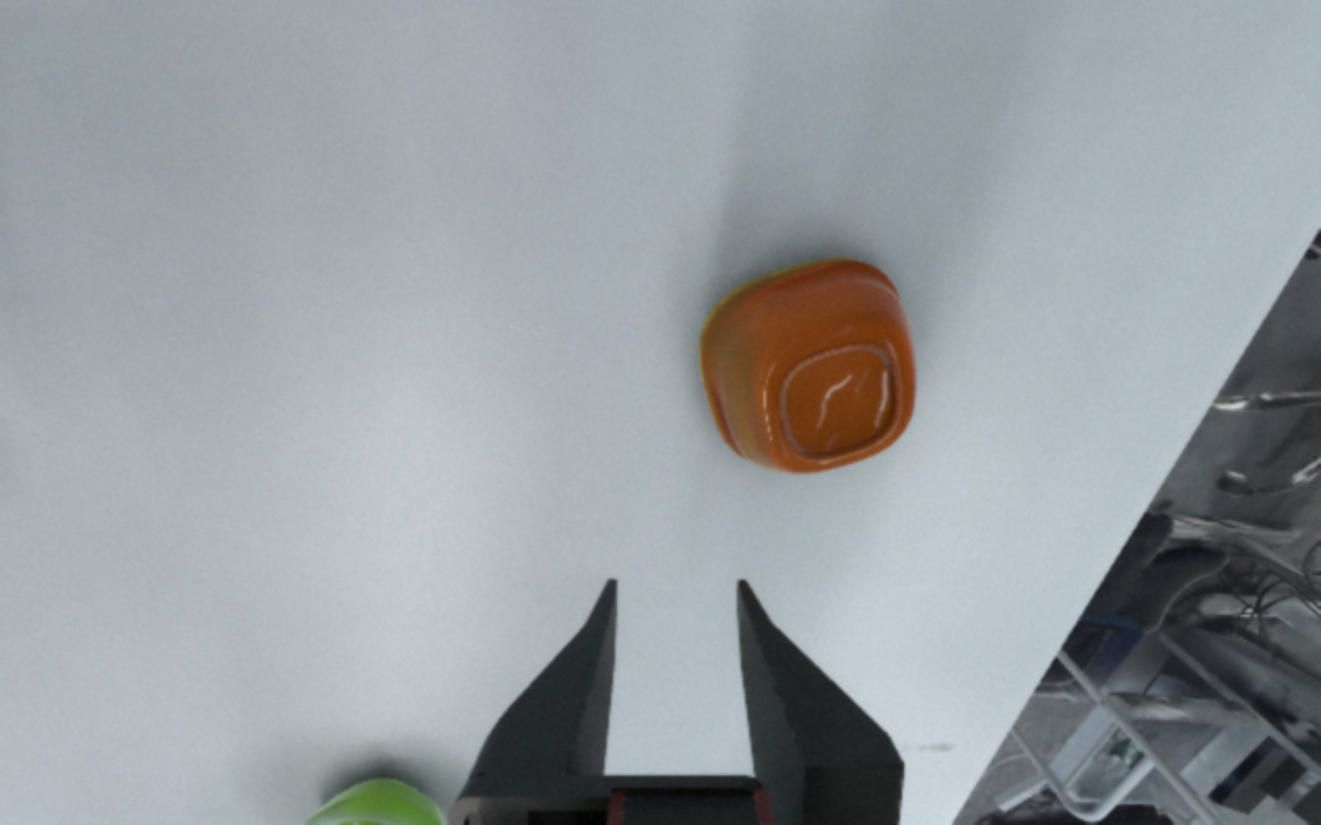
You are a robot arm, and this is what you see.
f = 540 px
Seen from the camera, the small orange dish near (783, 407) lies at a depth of 22.0 centimetres.
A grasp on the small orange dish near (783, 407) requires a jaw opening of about 8.9 centimetres.
